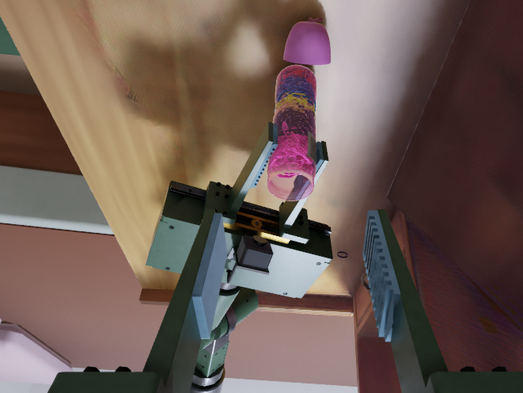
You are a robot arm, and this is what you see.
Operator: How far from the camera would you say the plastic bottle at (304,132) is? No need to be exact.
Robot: 12 in
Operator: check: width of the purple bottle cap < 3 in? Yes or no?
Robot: Yes
